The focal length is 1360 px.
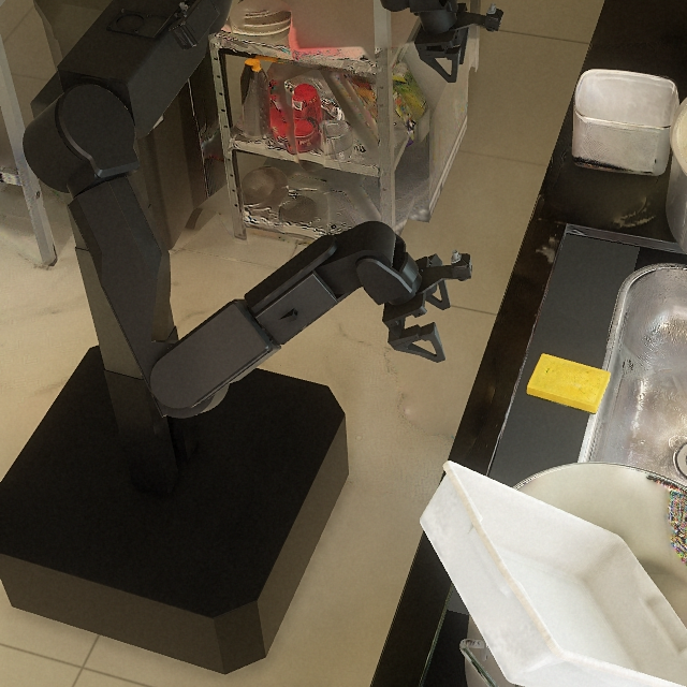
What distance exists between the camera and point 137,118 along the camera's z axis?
1.924 m

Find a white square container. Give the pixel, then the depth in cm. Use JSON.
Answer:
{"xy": [607, 137], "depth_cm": 228.6}

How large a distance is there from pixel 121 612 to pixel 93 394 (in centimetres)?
50.7

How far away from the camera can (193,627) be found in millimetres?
2582

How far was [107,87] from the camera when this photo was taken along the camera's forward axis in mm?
1887

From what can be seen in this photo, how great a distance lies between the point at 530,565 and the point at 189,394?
0.499 m

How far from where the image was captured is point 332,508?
9.623 feet

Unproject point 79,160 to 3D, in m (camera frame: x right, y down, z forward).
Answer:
(-0.353, -0.245, 1.820)

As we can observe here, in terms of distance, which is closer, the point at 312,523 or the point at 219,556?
the point at 219,556

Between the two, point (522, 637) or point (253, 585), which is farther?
point (253, 585)

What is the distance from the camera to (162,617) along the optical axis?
2.599 metres

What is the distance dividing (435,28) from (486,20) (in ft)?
0.273

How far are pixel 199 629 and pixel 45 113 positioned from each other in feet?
3.733

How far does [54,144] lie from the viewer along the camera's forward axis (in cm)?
182.1

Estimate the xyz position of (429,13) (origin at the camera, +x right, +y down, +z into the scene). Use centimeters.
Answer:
(13.7, -52.2, 214.7)

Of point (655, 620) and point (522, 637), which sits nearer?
point (522, 637)

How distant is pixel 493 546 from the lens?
144.0 cm

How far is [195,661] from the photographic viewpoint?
2685 mm
